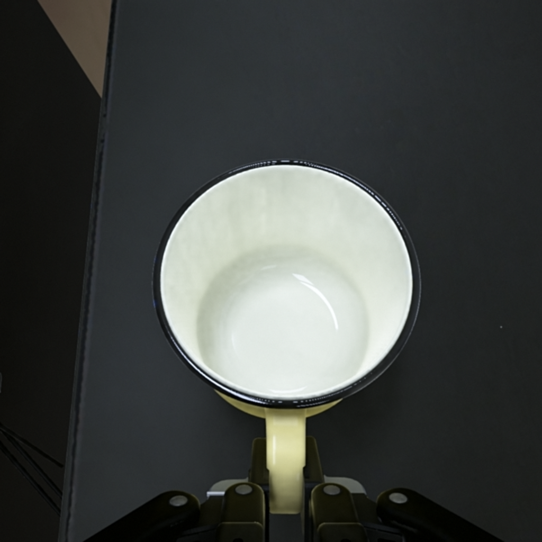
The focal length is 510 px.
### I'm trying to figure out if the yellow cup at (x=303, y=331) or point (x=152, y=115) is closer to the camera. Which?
The yellow cup at (x=303, y=331).

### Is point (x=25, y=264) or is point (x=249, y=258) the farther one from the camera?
Point (x=25, y=264).

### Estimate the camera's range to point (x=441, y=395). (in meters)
Approximately 0.268 meters.

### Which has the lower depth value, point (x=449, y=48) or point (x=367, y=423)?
Point (x=367, y=423).

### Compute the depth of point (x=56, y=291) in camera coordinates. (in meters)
Approximately 0.584 meters.

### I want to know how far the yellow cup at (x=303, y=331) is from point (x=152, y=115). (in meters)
Approximately 0.164 meters.

